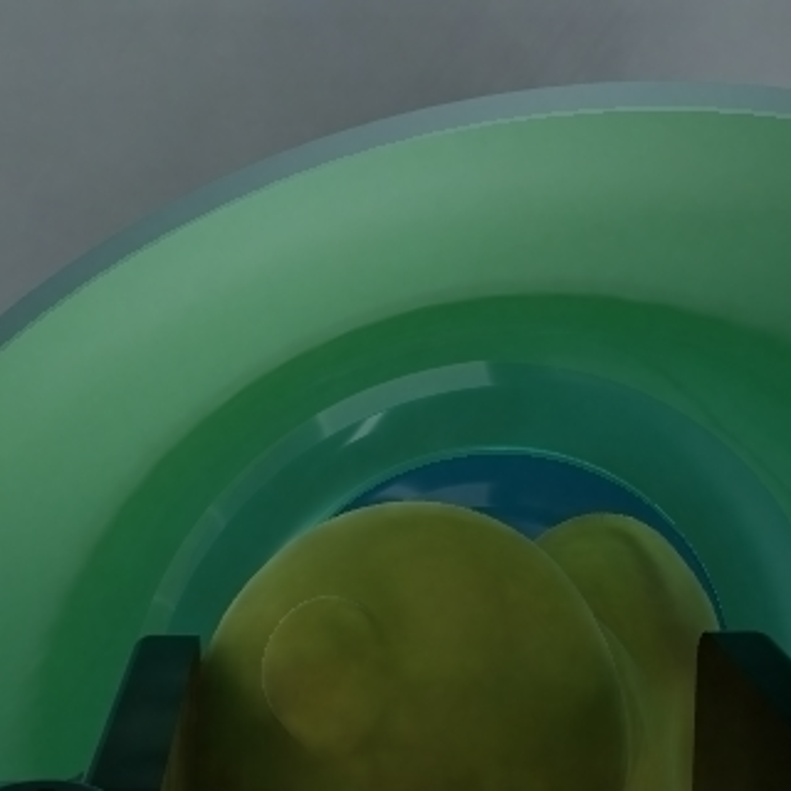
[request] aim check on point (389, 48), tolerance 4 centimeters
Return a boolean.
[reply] false
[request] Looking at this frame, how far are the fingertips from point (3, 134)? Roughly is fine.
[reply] 9 centimeters
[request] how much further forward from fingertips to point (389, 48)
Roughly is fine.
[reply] 5 centimeters
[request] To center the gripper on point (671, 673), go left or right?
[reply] right
